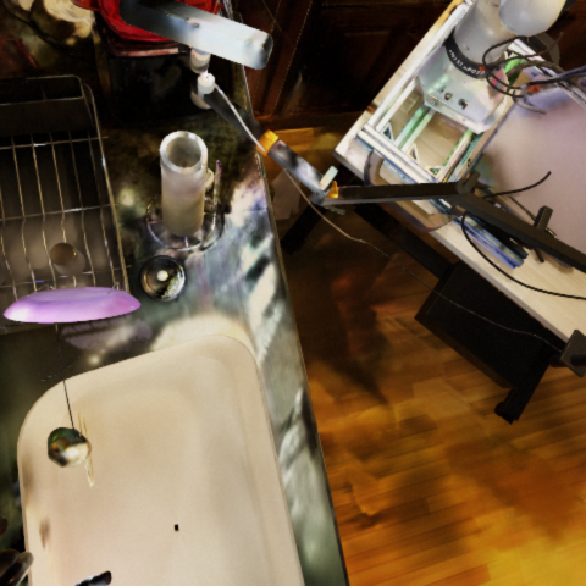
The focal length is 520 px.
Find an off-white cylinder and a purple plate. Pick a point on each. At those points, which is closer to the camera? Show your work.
Off-white cylinder: at (189, 205), depth ≈ 81.5 cm
Purple plate: at (114, 305), depth ≈ 68.9 cm
Compare the depths: 68.9 < 81.5
Closer: purple plate
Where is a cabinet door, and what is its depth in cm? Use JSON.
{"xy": [381, 32], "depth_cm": 152.0}
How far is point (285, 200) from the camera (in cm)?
200.4
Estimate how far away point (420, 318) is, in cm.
187.5
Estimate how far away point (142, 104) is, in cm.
92.8
